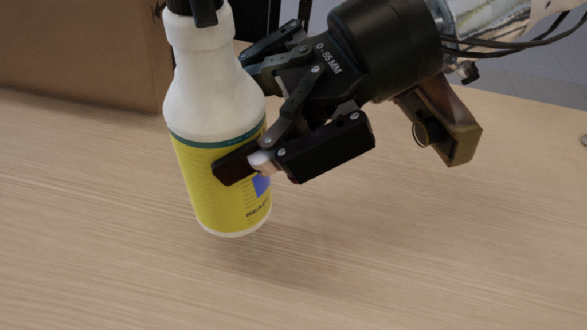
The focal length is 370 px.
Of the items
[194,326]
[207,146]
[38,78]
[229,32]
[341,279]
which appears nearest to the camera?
[229,32]

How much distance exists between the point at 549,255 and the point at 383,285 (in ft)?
0.68

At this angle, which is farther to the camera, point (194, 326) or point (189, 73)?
point (194, 326)

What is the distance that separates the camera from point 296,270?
14.43 inches

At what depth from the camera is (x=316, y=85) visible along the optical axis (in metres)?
0.24

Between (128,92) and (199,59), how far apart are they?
1.083 ft

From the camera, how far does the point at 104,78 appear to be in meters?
0.48

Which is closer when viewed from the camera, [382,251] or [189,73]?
[189,73]

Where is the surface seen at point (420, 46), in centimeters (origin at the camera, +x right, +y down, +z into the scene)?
(7.8, -7.3, 22.9)

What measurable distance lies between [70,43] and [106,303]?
12.70 inches

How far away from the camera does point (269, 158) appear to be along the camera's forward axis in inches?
9.14

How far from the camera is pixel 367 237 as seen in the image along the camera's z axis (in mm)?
406

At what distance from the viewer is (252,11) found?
0.77m

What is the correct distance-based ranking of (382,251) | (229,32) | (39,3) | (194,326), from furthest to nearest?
(39,3) → (382,251) → (194,326) → (229,32)

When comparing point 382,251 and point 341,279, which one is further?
point 382,251

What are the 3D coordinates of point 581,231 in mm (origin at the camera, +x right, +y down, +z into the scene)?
(349, 81, 449)

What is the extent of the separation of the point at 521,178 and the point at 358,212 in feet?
0.83

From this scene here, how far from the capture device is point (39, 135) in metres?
0.46

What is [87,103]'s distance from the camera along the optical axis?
0.52 meters

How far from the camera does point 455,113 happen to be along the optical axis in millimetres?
270

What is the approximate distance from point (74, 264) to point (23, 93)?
1.020 ft

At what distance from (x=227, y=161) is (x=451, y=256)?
0.935ft

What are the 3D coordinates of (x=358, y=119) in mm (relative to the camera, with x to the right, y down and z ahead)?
(37, -26, 212)
